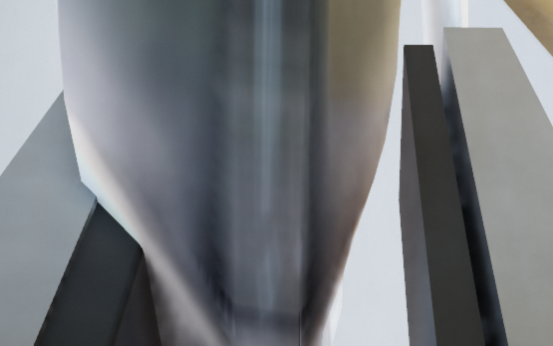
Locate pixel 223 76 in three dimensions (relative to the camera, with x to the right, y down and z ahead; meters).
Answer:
(-0.002, -0.004, 0.042)

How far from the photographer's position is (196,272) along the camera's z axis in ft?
0.16

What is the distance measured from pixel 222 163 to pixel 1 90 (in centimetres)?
21.1

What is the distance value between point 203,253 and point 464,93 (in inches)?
1.10

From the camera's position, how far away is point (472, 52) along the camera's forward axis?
7.4cm

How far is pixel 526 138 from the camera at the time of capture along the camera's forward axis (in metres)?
0.06

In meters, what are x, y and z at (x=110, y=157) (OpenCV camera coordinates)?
(-0.007, -0.001, 0.052)

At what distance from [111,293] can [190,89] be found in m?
0.01

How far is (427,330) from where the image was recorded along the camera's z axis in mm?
51

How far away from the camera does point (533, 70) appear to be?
40.4cm

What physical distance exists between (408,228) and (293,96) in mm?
30

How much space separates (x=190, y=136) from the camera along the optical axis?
45 mm

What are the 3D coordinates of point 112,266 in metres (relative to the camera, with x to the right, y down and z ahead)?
(-0.007, 0.004, 0.052)

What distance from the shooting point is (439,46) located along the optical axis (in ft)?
0.33

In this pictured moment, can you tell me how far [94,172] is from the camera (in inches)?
2.19

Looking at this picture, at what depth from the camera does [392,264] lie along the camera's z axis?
354mm
